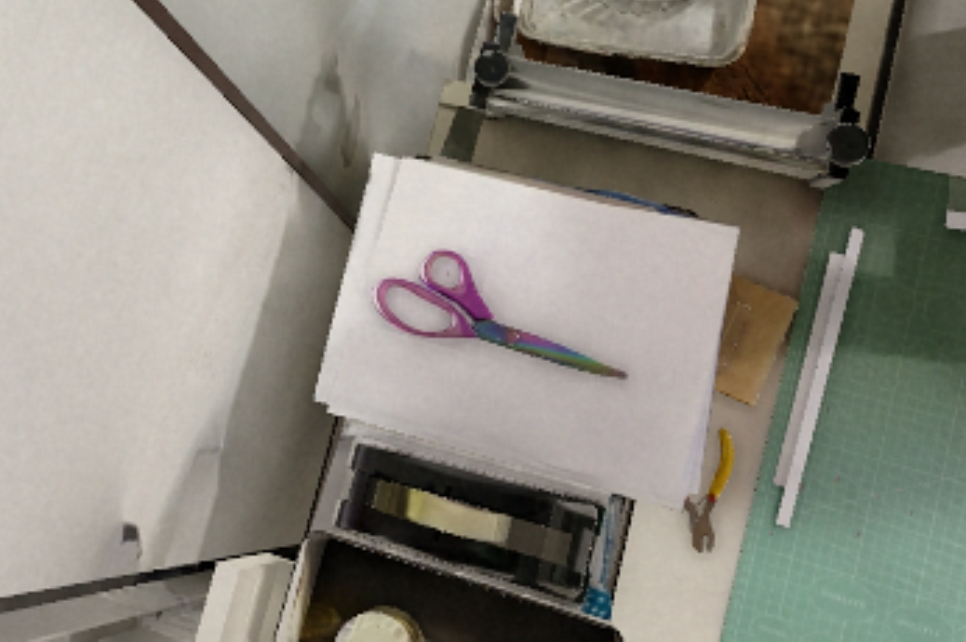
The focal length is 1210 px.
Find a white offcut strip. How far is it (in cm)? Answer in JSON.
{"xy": [794, 481], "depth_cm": 103.9}
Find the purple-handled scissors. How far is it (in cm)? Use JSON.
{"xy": [526, 344], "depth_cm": 96.1}
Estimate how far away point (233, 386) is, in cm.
107.7
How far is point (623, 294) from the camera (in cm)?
96.1
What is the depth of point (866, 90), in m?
1.853
